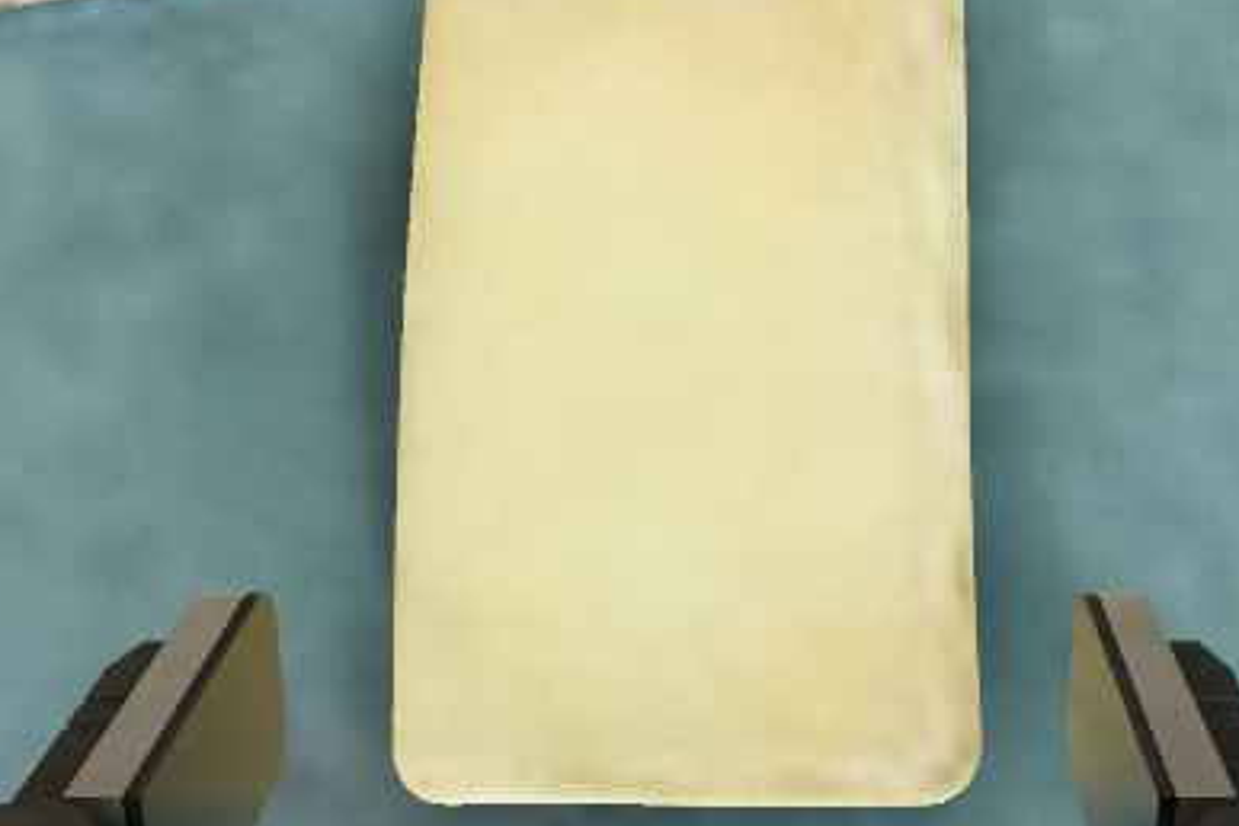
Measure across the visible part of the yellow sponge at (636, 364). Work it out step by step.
Actual size ≈ 6.9 cm
Opposite edges: (400, 364), (969, 364)
Apparent size = 969 − 400 = 569 px
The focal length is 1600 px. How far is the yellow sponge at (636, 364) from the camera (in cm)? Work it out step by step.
Distance from the camera = focal length × actual size ÷ apparent size = 1600 × 6.9 ÷ 569 = 19.4 cm
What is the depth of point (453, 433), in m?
0.19
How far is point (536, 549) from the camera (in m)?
0.19
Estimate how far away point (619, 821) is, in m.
0.21
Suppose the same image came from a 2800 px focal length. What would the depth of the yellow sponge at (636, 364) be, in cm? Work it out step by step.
Distance from the camera = focal length × actual size ÷ apparent size = 2800 × 6.9 ÷ 569 = 34.0 cm
